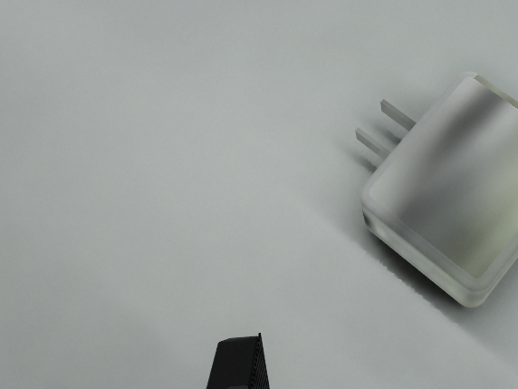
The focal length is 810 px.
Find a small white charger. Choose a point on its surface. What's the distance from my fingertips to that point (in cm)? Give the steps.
Where the fingertips would meet: at (431, 340), depth ~ 16.9 cm
Small white charger: at (463, 162), depth ~ 23.3 cm
Forward = object depth - fingertip depth = 23.3 - 16.9 = 6.4 cm
Right of the fingertips ~ 1.5 cm
Down from the fingertips ~ -3.2 cm
Straight-line distance = sqrt(forward**2 + right**2 + down**2) = sqrt(6.4**2 + 1.5**2 + (-3.2)**2) = 7.3 cm
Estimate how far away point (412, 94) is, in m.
0.278
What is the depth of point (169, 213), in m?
0.266
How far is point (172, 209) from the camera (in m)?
0.266
